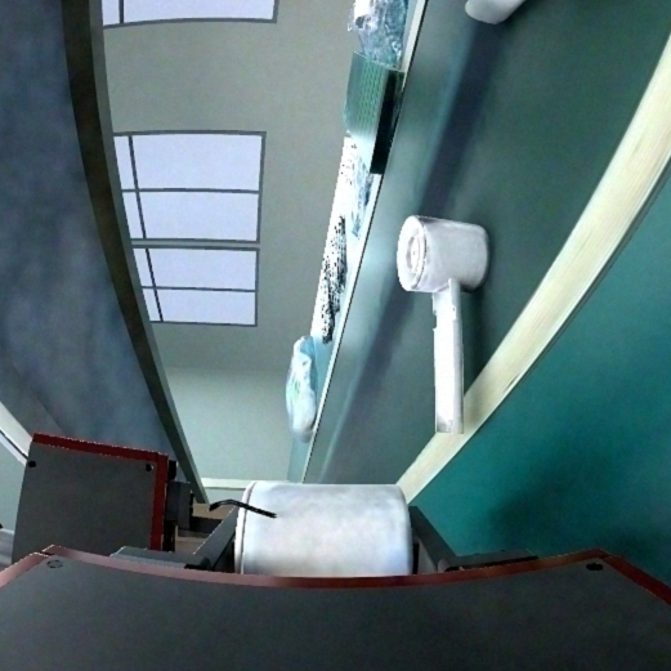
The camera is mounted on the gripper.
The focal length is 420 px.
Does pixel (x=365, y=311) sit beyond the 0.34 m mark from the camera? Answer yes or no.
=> Yes
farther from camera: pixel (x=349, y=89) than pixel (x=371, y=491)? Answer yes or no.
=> Yes
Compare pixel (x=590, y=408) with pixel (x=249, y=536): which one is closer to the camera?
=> pixel (x=249, y=536)
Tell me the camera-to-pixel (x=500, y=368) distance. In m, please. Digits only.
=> 0.268
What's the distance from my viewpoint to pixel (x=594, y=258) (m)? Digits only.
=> 0.180
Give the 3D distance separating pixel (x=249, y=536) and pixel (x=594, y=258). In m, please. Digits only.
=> 0.197
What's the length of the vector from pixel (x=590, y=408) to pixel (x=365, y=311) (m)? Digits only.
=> 0.521
